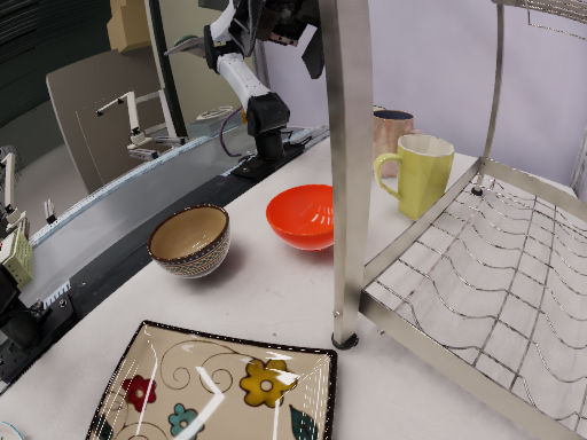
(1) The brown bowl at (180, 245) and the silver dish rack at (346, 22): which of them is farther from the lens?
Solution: the brown bowl
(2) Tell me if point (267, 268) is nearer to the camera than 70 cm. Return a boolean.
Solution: true
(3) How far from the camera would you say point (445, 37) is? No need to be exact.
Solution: 45 cm
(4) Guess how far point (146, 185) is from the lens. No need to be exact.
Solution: 61 cm
